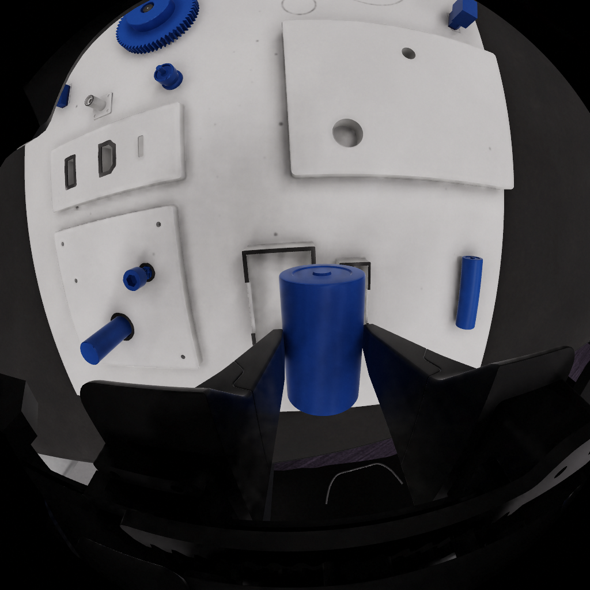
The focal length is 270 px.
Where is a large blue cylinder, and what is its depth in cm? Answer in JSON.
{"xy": [309, 344], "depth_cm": 9.7}
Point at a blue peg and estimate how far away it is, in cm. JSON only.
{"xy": [95, 355], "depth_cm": 13.0}
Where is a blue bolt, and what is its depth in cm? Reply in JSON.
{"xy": [132, 279], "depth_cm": 14.3}
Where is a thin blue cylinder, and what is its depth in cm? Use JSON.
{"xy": [464, 317], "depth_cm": 16.2}
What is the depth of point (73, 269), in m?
0.155
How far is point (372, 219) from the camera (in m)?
0.156
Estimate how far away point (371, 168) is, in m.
0.133
